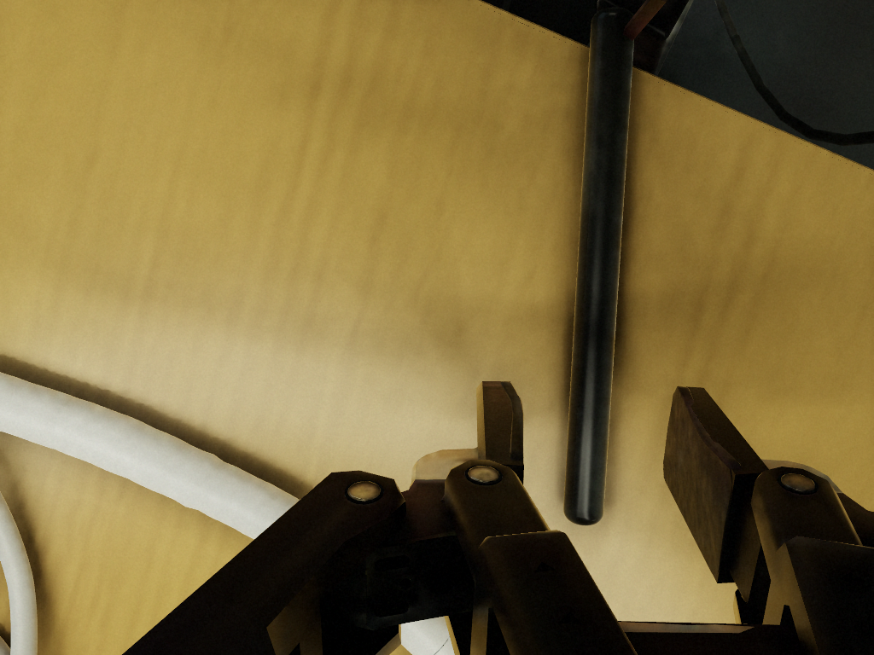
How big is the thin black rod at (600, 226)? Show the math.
True size ≈ 12.1 cm
Edges: (583, 525), (614, 7)
Size in pixels = √((614 - 583)² + (525 - 7)²) = 519 px
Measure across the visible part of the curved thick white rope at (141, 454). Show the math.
True size ≈ 1.4 cm
Edges: (131, 480), (153, 427)
Size in pixels = √((153 - 131)² + (480 - 427)²) = 57 px
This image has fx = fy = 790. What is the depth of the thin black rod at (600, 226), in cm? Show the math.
Depth = focal length · true size / size in pixels = 790 · 12.1 / 519 = 18.4 cm
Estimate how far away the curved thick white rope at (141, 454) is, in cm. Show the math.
Depth = focal length · true size / size in pixels = 790 · 1.4 / 57 = 19.4 cm
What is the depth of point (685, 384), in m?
0.199
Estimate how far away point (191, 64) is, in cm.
19.2
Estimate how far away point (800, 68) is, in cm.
112.9
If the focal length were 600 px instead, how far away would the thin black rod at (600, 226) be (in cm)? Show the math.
Depth = focal length · true size / size in pixels = 600 · 12.1 / 519 = 14.0 cm
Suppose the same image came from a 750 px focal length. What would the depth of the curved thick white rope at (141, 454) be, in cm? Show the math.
Depth = focal length · true size / size in pixels = 750 · 1.4 / 57 = 18.4 cm
